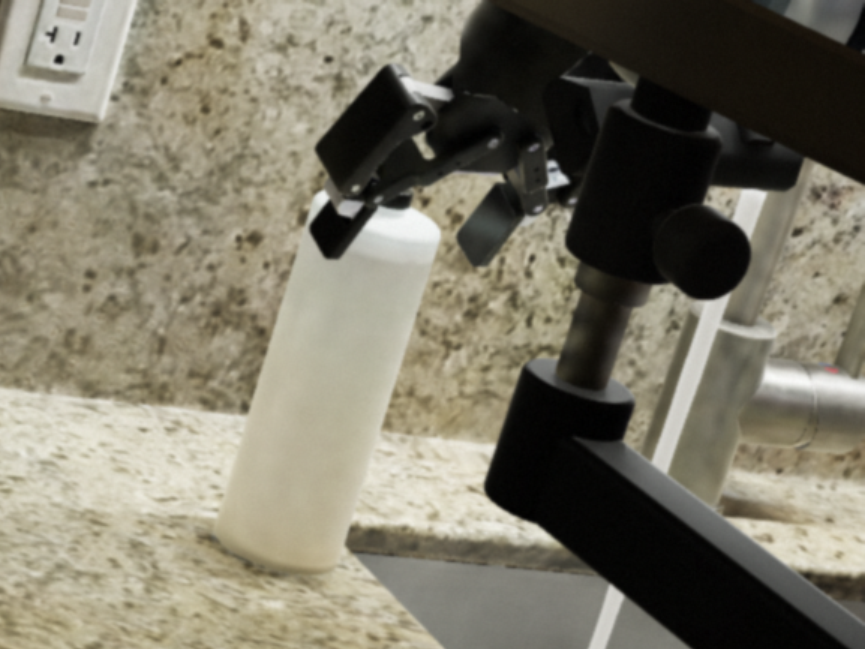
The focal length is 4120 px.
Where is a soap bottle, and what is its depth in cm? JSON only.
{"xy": [317, 357], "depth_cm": 191.7}
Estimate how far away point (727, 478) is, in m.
2.285
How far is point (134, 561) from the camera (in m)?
1.911
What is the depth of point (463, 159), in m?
1.845
